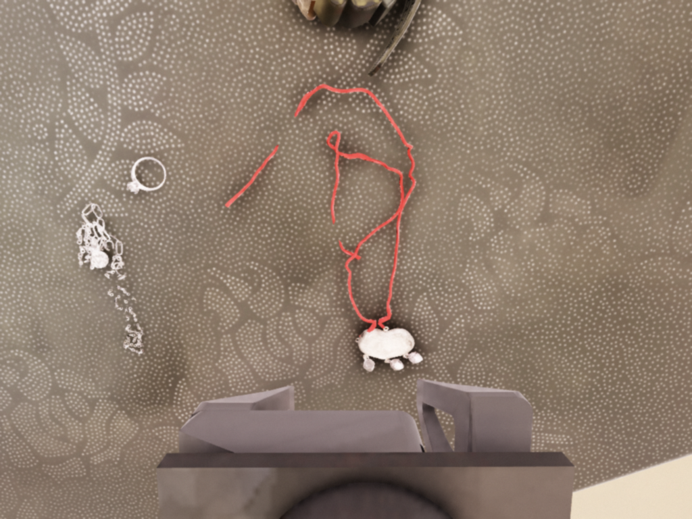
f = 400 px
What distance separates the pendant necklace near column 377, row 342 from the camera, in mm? approximately 248 millimeters
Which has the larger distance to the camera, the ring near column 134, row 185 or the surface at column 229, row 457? the ring near column 134, row 185
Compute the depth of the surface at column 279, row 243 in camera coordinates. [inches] approximately 9.6 inches
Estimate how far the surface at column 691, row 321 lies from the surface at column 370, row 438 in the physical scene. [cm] approximately 25.9 centimeters
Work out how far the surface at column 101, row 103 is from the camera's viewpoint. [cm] approximately 22.4 centimeters
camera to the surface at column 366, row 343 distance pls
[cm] approximately 24.8 centimeters
